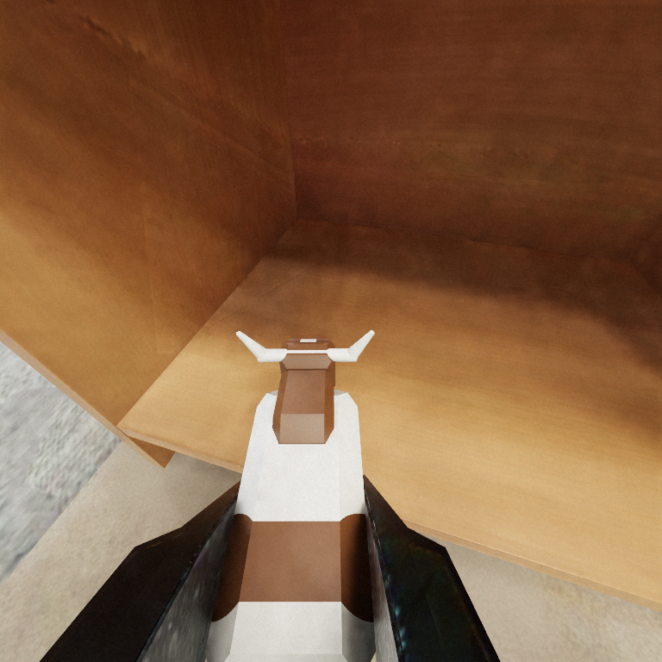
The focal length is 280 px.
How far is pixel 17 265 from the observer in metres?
0.11

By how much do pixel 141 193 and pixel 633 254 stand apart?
1.437 feet

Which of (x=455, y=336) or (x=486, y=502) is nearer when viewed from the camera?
(x=486, y=502)

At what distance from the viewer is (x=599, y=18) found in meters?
0.20

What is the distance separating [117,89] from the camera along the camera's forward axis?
13.0cm

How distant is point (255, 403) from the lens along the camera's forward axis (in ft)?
0.58

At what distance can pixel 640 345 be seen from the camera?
8.36 inches

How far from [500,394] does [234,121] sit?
0.892 ft

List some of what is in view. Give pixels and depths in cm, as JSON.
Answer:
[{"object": "ox", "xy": [311, 605], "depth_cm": 4.9}]

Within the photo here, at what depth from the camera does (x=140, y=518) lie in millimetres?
192

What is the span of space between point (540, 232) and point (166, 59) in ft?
1.14

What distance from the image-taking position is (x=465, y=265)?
28.8 centimetres

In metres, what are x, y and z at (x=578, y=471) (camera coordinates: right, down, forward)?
(0.131, 0.075, 0.149)

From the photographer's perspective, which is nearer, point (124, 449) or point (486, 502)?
point (486, 502)

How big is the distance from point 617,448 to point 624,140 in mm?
254

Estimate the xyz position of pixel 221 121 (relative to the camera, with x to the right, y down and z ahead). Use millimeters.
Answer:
(-77, -148, 199)

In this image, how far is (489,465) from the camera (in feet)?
0.49
